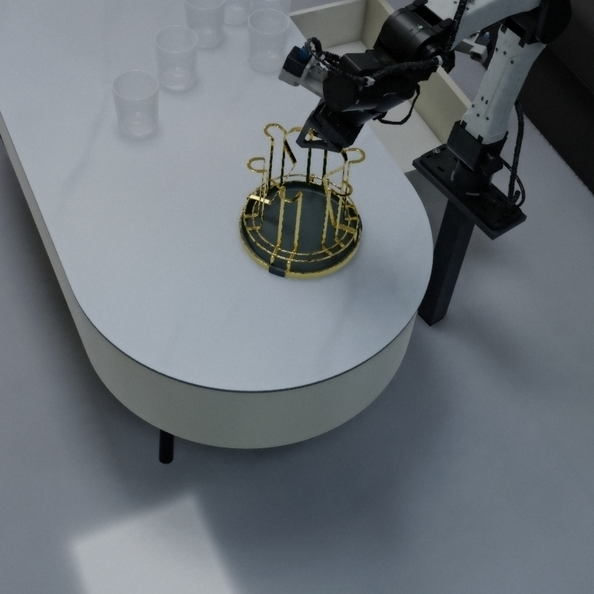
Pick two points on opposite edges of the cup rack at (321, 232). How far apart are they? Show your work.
Actual size ≈ 18.4 cm
Opposite edges: (248, 195), (357, 211)
Size in the image = √((357 − 248)² + (211 − 195)²) = 110 px
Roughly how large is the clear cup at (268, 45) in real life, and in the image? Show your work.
Actual size ≈ 11.9 cm
Opposite edges: (268, 8), (268, 72)
Size in the image = 72 − 8 = 64 px
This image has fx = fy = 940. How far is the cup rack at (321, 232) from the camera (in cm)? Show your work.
Distance from the camera = focal length × actual size ÷ size in the image = 940 × 18.4 ÷ 110 = 157.2 cm
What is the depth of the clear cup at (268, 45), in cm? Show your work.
Distance from the camera = focal length × actual size ÷ size in the image = 940 × 11.9 ÷ 64 = 174.8 cm
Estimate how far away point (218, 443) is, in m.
1.49
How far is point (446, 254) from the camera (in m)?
1.76
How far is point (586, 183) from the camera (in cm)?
222.7
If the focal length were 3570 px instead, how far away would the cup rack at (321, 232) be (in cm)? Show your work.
Distance from the camera = focal length × actual size ÷ size in the image = 3570 × 18.4 ÷ 110 = 597.2 cm
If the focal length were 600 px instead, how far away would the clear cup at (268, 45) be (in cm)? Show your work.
Distance from the camera = focal length × actual size ÷ size in the image = 600 × 11.9 ÷ 64 = 111.6 cm
